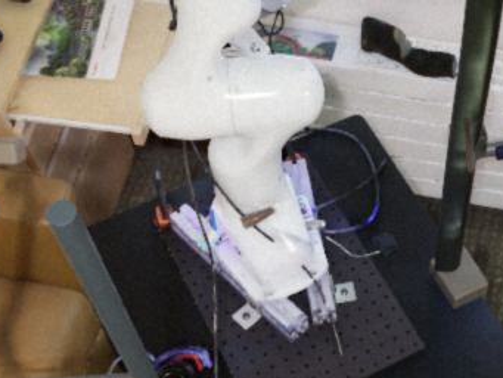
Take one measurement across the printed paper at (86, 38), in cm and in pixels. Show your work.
Physical span ≈ 18.1 cm
Edge pixels: (38, 36), (125, 40)
Span in pixels = sqrt((125 - 38)^2 + (40 - 36)^2) = 87 px
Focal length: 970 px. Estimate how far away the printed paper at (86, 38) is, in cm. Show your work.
Distance = focal length * physical span / span in pixels = 970 * 18.1 / 87 = 201.8 cm
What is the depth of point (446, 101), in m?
2.14
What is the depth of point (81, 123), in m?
1.92
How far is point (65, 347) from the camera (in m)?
1.96
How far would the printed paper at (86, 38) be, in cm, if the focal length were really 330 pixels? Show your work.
Distance = focal length * physical span / span in pixels = 330 * 18.1 / 87 = 68.7 cm
